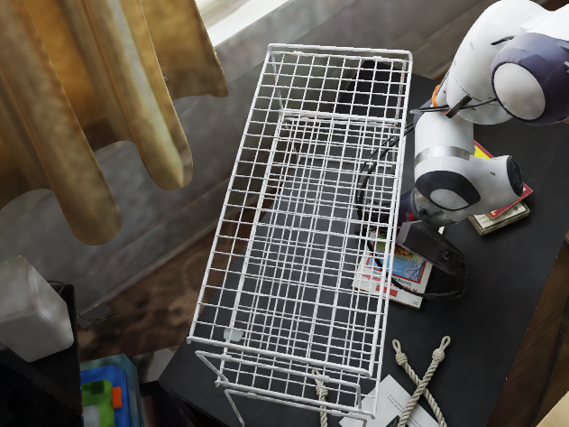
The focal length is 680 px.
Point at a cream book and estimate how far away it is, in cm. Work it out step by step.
Position in the image: (481, 224)
Opposite edges: (473, 226), (530, 210)
Span in the image = √((530 − 473)² + (226 − 210)²) = 59 px
Real span ≈ 11.1 cm
Distance from the camera = focal length × real span ÷ span in the image = 680 × 11.1 ÷ 59 = 127.9 cm
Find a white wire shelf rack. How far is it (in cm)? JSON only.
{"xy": [311, 401], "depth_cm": 102.2}
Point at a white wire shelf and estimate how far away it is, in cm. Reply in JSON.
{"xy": [232, 334], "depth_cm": 92.2}
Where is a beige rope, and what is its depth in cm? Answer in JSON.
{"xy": [422, 385], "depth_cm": 118.7}
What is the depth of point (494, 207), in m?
1.129
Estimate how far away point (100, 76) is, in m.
1.137
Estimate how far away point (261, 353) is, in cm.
88.2
